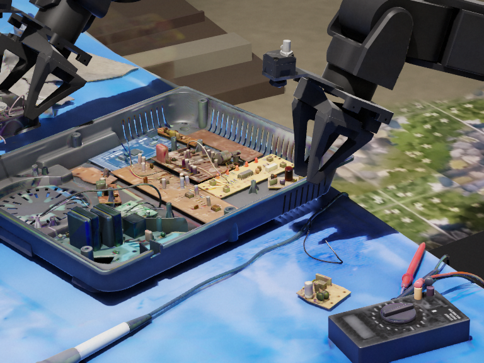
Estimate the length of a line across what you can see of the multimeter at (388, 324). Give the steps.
Real size ≈ 12.4 cm
Endpoints: (330, 340), (455, 306)
Size in the image = sqrt((455 - 330)^2 + (340 - 306)^2) = 130 px
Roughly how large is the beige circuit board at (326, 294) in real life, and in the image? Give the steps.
Real size ≈ 3.8 cm
Endpoints: (306, 281), (338, 302)
Size in the image = sqrt((338 - 306)^2 + (302 - 281)^2) = 38 px
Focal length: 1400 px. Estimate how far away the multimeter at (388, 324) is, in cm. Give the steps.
Depth = focal length * real size / size in the image = 1400 * 12.4 / 130 = 133.5 cm
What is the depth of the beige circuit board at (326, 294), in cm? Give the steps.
Depth = focal length * real size / size in the image = 1400 * 3.8 / 38 = 140.0 cm
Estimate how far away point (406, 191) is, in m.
3.182
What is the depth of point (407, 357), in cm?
130.6
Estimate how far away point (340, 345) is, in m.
1.317
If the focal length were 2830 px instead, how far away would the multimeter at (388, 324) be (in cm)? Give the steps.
Depth = focal length * real size / size in the image = 2830 * 12.4 / 130 = 269.9 cm
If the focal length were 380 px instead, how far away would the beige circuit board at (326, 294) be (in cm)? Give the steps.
Depth = focal length * real size / size in the image = 380 * 3.8 / 38 = 38.0 cm
